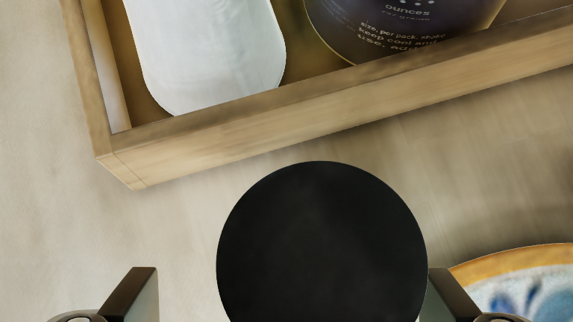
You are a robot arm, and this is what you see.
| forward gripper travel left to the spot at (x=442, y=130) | 8.5 centimeters |
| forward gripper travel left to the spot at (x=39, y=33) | 10.5 centimeters |
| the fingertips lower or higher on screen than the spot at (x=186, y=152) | lower |
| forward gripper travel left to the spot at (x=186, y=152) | 4.8 centimeters |
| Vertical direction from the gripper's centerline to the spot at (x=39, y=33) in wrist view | up |
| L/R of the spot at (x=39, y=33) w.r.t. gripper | left |
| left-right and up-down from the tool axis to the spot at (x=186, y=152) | left: 3.9 centimeters, up: 3.5 centimeters |
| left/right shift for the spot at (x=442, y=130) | right: 6.7 centimeters |
